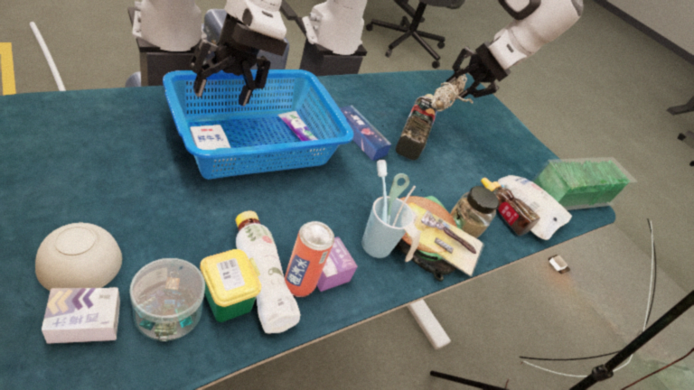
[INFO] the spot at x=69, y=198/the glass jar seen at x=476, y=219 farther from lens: glass jar seen at x=476, y=219
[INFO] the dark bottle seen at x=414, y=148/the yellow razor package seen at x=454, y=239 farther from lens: dark bottle
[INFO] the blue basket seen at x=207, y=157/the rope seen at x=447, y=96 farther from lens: rope
